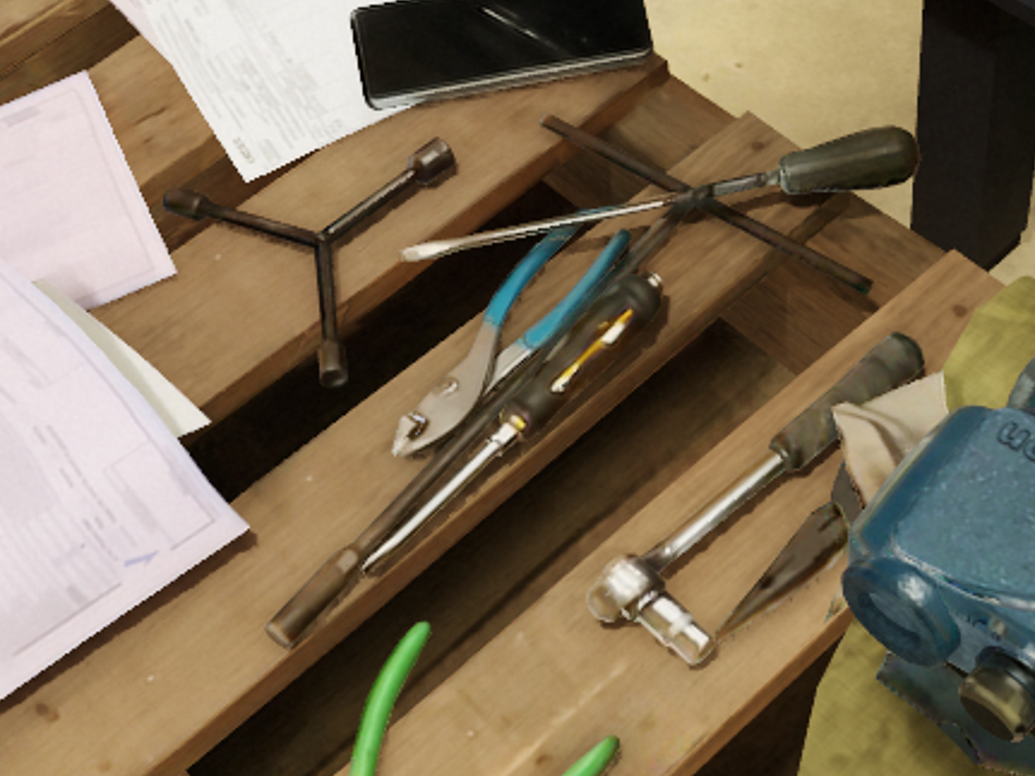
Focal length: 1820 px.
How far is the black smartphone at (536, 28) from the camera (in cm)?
101.0
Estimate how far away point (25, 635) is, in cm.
79.6
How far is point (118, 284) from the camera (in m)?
0.937
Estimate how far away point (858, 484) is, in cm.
77.8
